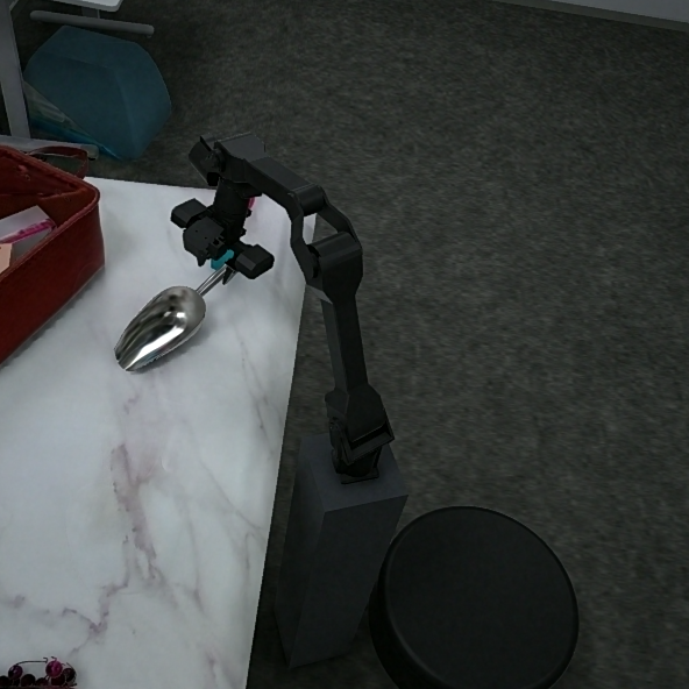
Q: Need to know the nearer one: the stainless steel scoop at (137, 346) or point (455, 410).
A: the stainless steel scoop at (137, 346)
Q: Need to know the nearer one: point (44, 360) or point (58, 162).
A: point (44, 360)
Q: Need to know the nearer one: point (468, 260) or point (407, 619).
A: point (407, 619)
